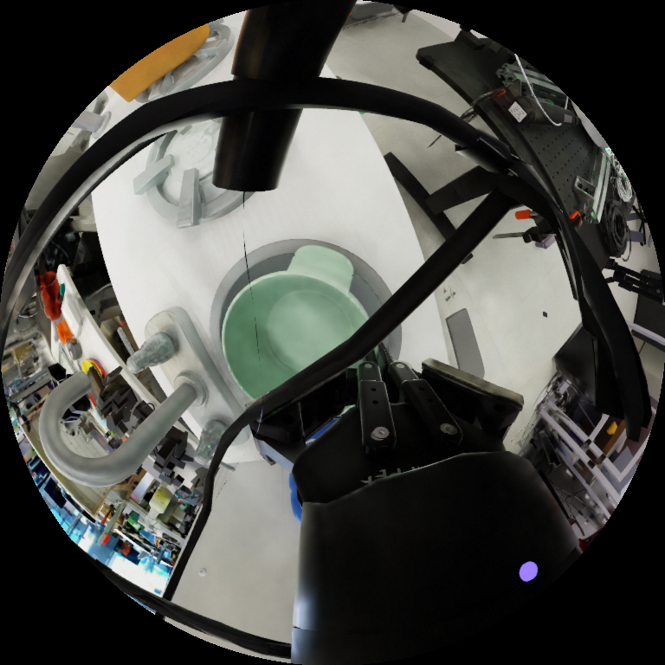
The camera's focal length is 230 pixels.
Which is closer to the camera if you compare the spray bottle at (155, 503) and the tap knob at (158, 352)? That's the tap knob.
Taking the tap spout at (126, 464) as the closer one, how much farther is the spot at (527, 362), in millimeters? Roughly 1054 mm farther from the camera.
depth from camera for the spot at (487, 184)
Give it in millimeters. It's about 415 mm away.
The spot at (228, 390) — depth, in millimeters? 202 mm.
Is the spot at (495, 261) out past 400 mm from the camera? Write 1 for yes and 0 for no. 1
